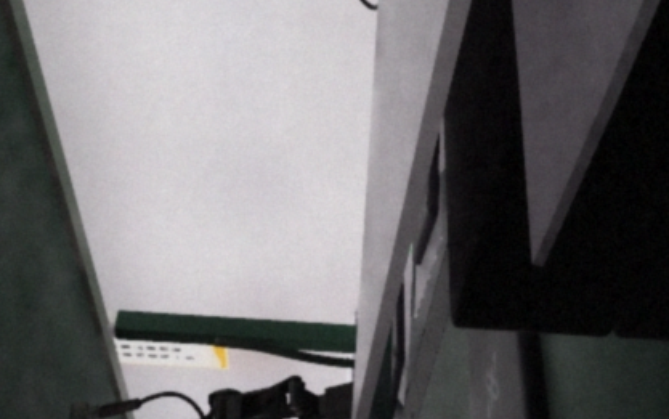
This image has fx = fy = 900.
Which is further into the scene, the spot at (12,0) or the spot at (257,334)?
the spot at (257,334)
Looking at this photo, what's the depth of the spot at (509,326)?
190 mm
How far does the camera sit from the spot at (579,384)?
329 mm
Need depth of the spot at (586,69) from the camera.
95 mm
Which one is closer to the lens, the spot at (668,389) or the spot at (405,164), in this image?
the spot at (405,164)
